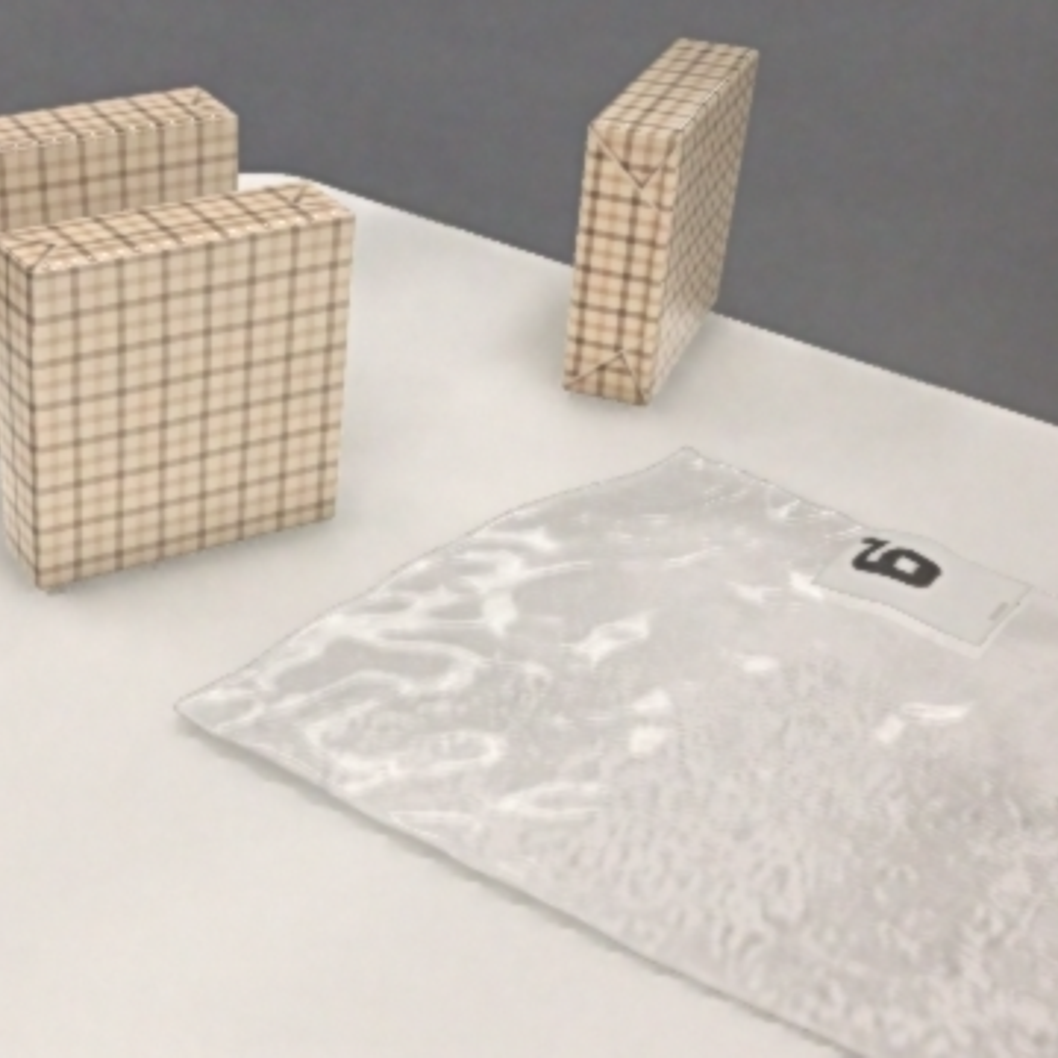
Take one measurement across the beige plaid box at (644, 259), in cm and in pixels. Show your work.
Actual size ~ 13.5 cm
Edge pixels: (620, 402), (683, 38)
Apparent size = sqrt((683 - 620)**2 + (402 - 38)**2) = 369 px
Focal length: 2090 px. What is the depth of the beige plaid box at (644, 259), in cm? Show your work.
Distance from the camera = focal length * actual size / apparent size = 2090 * 13.5 / 369 = 76.5 cm
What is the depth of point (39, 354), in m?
0.579
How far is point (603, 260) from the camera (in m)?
0.702
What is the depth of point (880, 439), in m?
0.708
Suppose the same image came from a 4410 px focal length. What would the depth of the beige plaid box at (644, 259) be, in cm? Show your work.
Distance from the camera = focal length * actual size / apparent size = 4410 * 13.5 / 369 = 161.3 cm
